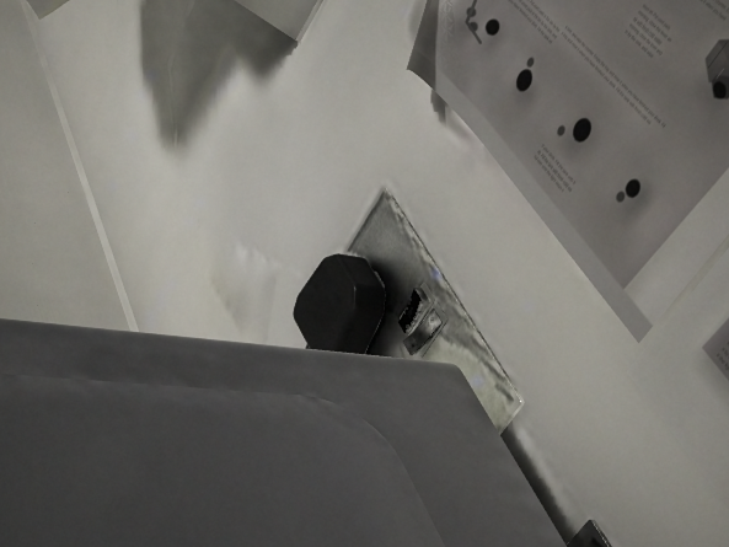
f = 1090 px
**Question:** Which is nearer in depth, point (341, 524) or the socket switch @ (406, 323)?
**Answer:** point (341, 524)

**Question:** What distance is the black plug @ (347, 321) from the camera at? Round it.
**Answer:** 52cm

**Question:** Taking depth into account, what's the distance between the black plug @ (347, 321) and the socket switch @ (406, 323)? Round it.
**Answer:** 3cm

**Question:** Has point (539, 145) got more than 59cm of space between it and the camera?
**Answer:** no

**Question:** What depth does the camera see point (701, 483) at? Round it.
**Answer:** 38cm

